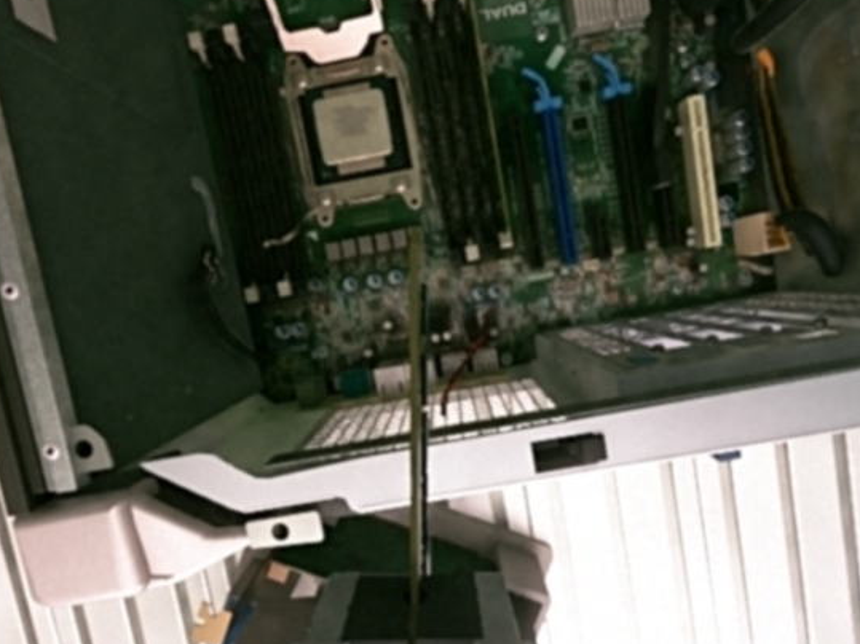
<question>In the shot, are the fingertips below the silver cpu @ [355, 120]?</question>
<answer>yes</answer>
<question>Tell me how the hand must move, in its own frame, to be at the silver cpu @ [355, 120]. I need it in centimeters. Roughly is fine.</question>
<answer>left 5; up 16; forward 19</answer>
